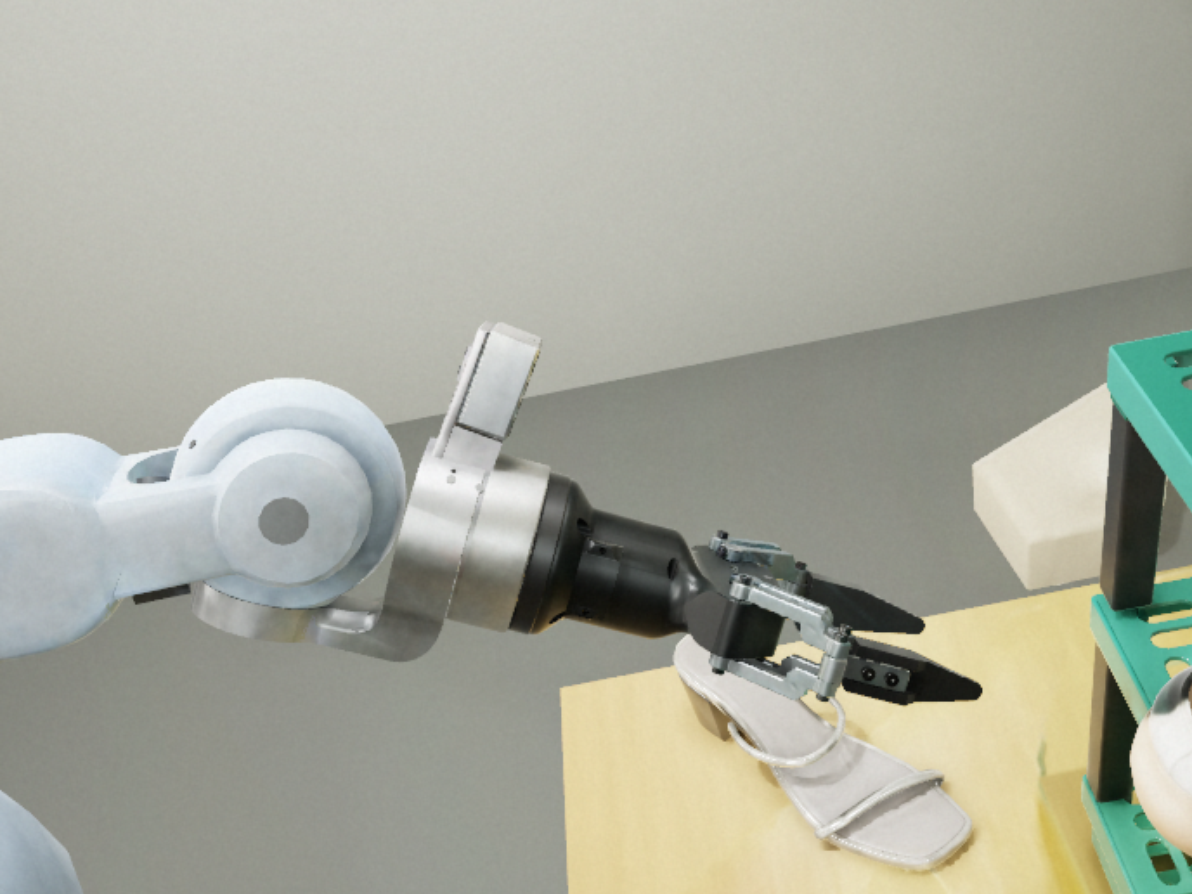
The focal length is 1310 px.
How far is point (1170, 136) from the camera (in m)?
2.025
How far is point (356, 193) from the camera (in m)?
1.956
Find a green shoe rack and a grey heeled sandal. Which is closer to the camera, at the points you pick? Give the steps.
Green shoe rack: pixel (1132, 683), depth ≈ 73.9 cm
Grey heeled sandal: pixel (922, 834), depth ≈ 96.2 cm
Comparison: 73.9 < 96.2
Answer: green shoe rack
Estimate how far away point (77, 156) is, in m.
1.882
